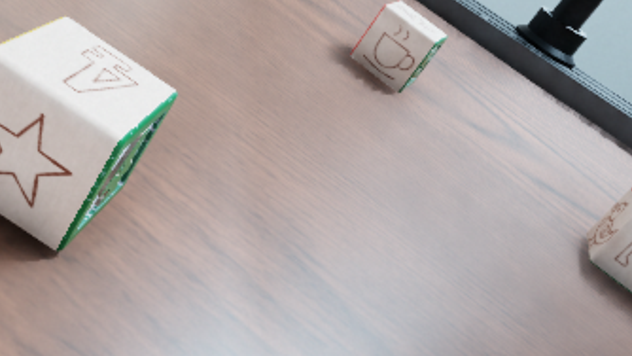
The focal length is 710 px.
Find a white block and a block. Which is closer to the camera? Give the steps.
White block: at (50, 124), depth ≈ 13.1 cm
Block: at (403, 55), depth ≈ 33.3 cm
Comparison: 13.1 < 33.3
Closer: white block
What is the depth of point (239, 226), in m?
0.183
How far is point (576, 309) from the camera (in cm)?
25.4
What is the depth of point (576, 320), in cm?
24.6
